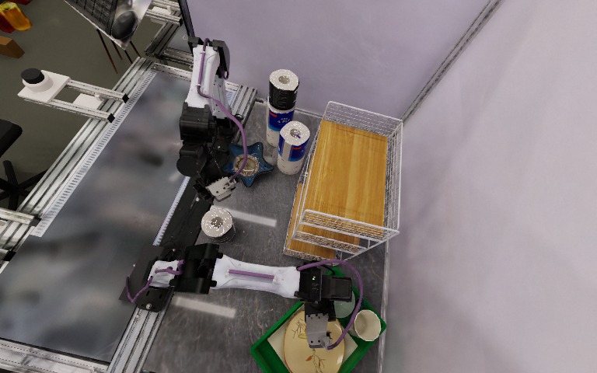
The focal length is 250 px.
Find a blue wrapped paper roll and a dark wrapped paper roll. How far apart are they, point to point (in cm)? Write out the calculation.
Blue wrapped paper roll: pixel (295, 137), depth ≈ 88.3 cm
Dark wrapped paper roll: pixel (281, 87), depth ≈ 83.0 cm
Gap across the image ≈ 16.3 cm
Depth gap = 88.3 − 83.0 = 5.3 cm
Distance = √(gap across the image² + depth gap²) = √(16.3² + 5.3²) = 17.1 cm
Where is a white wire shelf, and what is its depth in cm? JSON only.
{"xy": [357, 252], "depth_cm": 70.2}
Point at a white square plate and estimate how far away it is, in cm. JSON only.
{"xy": [277, 336], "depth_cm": 78.8}
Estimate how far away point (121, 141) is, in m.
1.020
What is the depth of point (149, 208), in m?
0.921
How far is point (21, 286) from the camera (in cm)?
76.3
